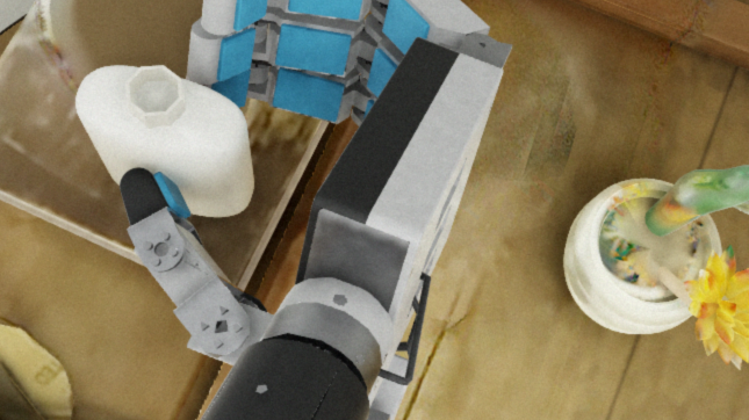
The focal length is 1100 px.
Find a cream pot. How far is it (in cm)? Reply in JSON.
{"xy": [659, 260], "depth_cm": 63.1}
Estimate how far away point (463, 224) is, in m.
0.69
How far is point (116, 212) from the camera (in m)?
0.56
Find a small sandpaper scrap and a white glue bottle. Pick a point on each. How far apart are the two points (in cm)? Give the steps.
Small sandpaper scrap: at (16, 359), depth ~ 61.5 cm
White glue bottle: at (165, 127), depth ~ 45.1 cm
Offset across the image ~ 18.3 cm
Depth offset = 61.5 - 45.1 = 16.4 cm
Straight-line distance = sqrt(offset across the image**2 + depth offset**2) = sqrt(18.3**2 + 16.4**2) = 24.6 cm
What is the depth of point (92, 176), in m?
0.56
